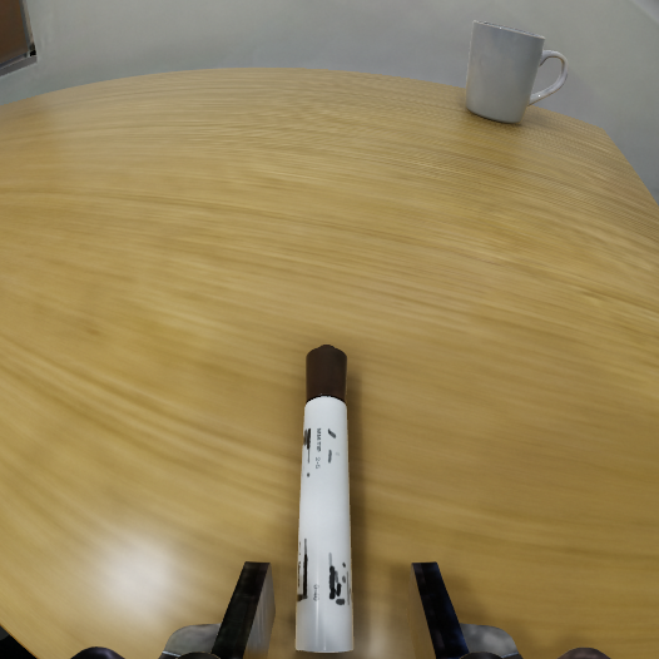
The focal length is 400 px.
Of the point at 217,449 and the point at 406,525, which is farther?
the point at 217,449

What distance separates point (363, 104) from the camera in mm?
439

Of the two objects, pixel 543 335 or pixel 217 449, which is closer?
pixel 217 449

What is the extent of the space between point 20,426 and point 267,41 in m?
0.87

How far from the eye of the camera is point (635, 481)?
0.14m

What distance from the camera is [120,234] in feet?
0.84

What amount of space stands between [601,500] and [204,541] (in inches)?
6.38

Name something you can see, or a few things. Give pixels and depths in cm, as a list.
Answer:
- white mug (489, 88): 39.0 cm
- whiteboard marker (316, 540): 11.3 cm

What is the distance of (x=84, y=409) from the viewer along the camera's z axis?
163 millimetres

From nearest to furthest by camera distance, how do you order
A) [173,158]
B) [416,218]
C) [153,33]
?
[416,218] < [173,158] < [153,33]

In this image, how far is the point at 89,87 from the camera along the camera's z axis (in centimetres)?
67.9

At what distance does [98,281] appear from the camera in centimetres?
22.3

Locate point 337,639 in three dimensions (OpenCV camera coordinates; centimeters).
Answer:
(0.2, 9.0, 9.2)

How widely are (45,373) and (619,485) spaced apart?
286 mm

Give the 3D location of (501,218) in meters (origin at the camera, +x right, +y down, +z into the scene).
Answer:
(0.126, -0.082, 0.268)

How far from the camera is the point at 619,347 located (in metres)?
0.19

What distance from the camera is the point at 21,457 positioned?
0.471 feet

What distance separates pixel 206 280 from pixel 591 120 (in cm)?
81.3
